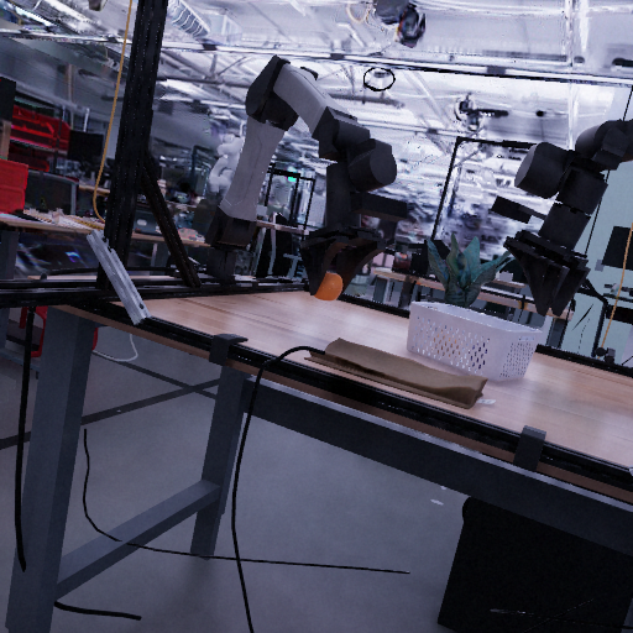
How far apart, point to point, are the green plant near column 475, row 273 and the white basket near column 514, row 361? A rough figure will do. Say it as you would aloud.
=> thirty-six centimetres
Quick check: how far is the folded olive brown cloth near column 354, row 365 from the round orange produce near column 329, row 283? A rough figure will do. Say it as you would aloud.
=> eighteen centimetres
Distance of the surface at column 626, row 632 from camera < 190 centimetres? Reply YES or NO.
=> YES
